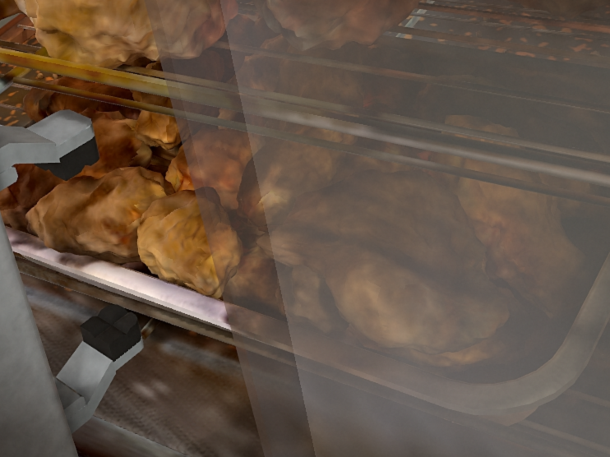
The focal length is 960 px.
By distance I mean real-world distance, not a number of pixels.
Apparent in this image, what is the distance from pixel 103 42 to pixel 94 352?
0.446 ft

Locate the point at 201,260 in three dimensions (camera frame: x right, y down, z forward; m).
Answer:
(-0.040, 0.013, 0.371)

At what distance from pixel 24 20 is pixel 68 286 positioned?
1.083 feet

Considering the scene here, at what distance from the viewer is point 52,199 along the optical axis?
0.41 meters

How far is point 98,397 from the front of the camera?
37.2 centimetres

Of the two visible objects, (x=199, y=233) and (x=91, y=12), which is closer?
(x=91, y=12)

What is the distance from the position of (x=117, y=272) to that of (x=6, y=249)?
0.314 ft

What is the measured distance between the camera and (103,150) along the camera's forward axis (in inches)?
16.60

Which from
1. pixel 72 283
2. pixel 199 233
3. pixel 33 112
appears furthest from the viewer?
pixel 33 112

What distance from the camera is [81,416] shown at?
0.37 m

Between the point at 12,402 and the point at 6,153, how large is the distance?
88 millimetres

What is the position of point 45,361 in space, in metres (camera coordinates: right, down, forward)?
(-0.090, 0.046, 0.332)

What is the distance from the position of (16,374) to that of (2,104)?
31.4cm

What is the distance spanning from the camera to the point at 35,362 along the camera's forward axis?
327 mm

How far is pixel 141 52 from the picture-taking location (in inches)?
11.87

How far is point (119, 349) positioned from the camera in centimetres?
37.4

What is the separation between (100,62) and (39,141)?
3.2cm

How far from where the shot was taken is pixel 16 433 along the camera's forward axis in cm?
33.2

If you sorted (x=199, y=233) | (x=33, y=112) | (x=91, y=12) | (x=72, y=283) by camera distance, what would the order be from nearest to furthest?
1. (x=91, y=12)
2. (x=199, y=233)
3. (x=72, y=283)
4. (x=33, y=112)

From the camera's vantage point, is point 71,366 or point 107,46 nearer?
point 107,46

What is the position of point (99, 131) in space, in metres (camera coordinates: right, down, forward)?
(-0.092, -0.043, 0.425)

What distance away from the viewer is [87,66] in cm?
28.0

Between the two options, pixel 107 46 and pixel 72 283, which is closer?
pixel 107 46
